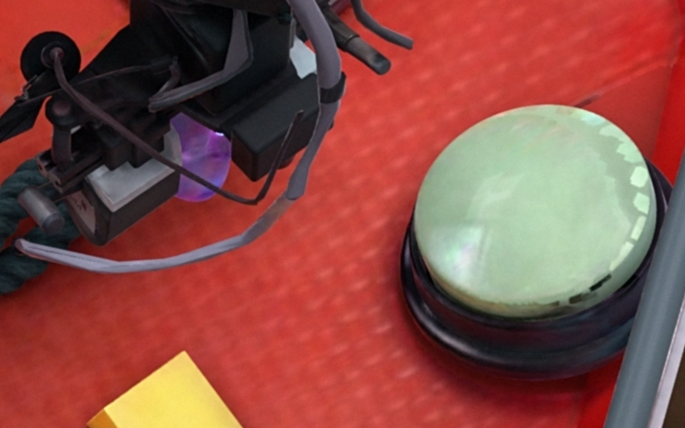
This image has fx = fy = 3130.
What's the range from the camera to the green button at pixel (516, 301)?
0.921 m
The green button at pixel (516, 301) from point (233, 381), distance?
0.093 m
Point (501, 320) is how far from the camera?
0.928 m
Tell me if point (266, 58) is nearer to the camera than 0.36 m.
nope
